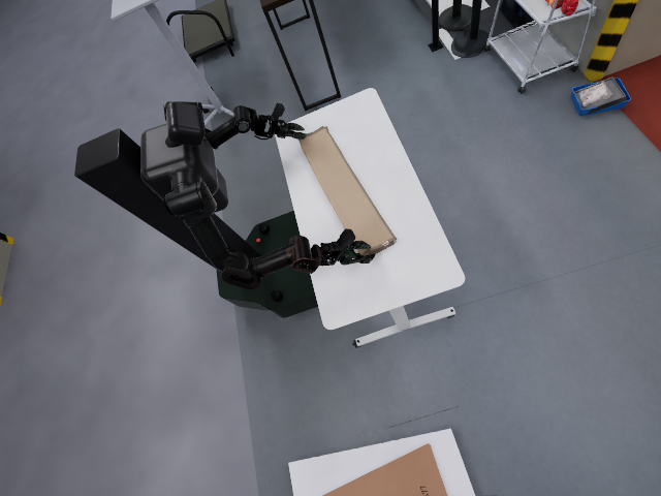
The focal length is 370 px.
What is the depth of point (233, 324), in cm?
248.3
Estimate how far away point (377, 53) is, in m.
3.259
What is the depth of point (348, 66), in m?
3.282
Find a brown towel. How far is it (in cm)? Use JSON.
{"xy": [355, 198], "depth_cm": 170.8}
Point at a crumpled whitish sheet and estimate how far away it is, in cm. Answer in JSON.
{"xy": [590, 93], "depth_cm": 243.3}
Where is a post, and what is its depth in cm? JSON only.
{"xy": [464, 41], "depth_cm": 299.4}
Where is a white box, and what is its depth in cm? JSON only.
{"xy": [308, 474], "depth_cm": 189.9}
